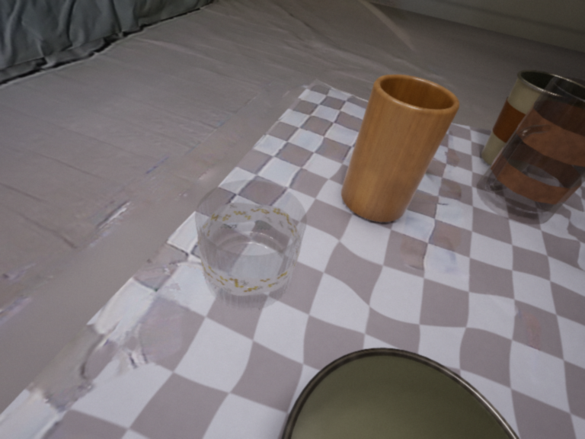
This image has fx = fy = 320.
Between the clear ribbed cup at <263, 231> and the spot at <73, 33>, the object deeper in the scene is the spot at <73, 33>.
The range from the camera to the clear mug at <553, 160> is 0.306 m.
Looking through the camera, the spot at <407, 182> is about 0.292 m away.
